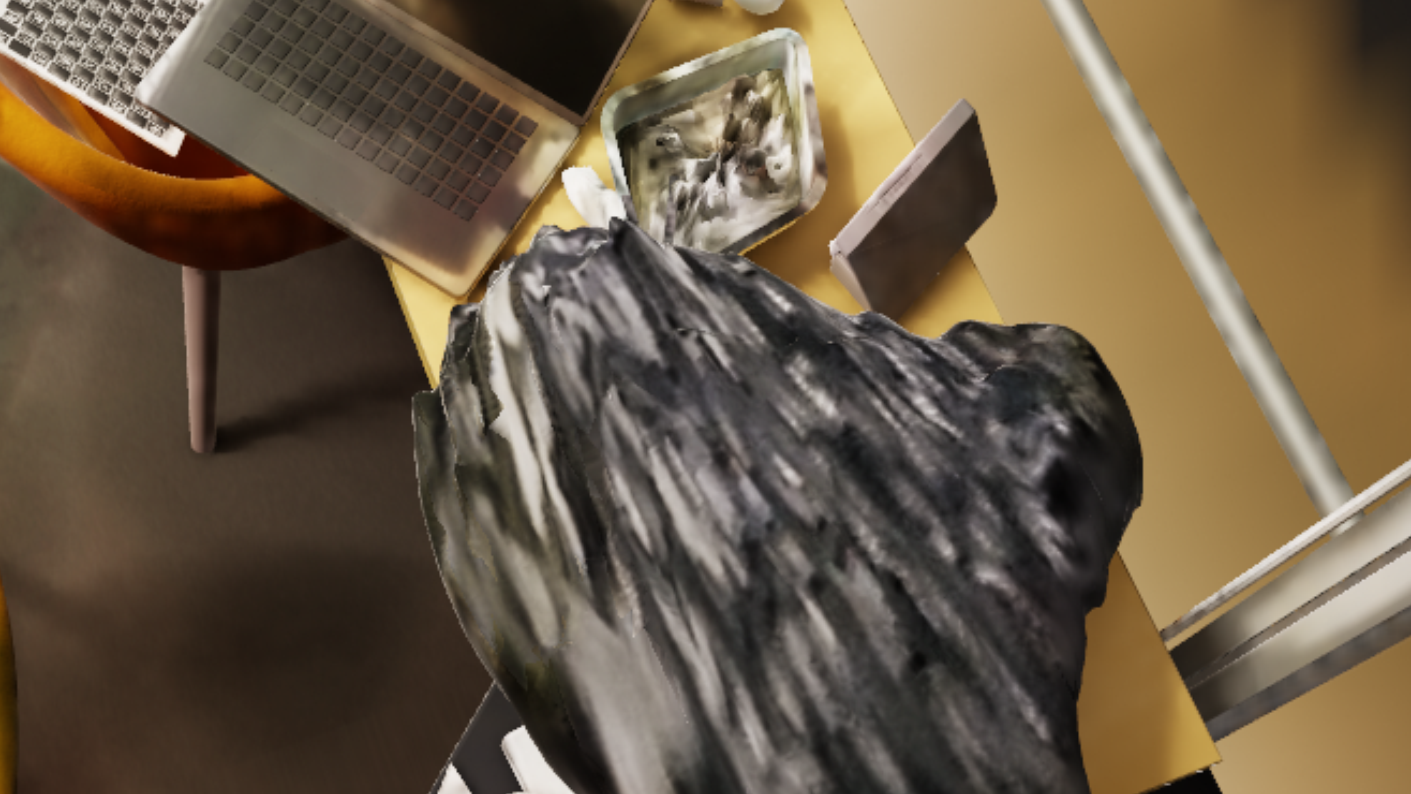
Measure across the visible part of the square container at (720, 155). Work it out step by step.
Real span ≈ 18.3 cm
Endpoints: (617, 196), (818, 117)
Apparent span = sqrt((818 - 617)^2 + (196 - 117)^2) = 216 px
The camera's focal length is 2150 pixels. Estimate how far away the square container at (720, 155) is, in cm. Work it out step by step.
Distance = focal length * real span / apparent span = 2150 * 18.3 / 216 = 182.2 cm
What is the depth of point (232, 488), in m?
2.396
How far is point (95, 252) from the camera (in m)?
2.506
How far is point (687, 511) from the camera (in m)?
1.528
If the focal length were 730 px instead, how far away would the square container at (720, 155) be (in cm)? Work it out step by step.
Distance = focal length * real span / apparent span = 730 * 18.3 / 216 = 61.8 cm
